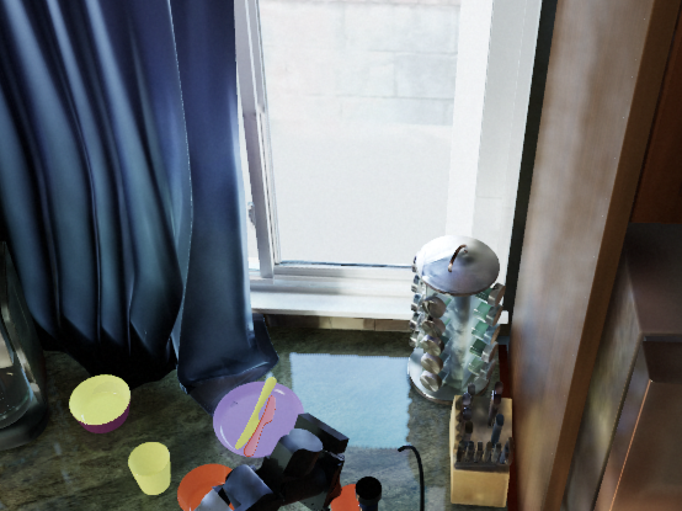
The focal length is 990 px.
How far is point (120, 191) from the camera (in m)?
1.88
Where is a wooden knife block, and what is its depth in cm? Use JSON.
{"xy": [469, 427], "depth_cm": 169.0}
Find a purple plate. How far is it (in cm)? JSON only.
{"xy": [225, 421], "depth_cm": 204.2}
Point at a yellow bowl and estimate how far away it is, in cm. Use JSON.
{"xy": [101, 394], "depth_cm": 207.1}
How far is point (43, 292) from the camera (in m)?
2.08
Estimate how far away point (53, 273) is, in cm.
203.9
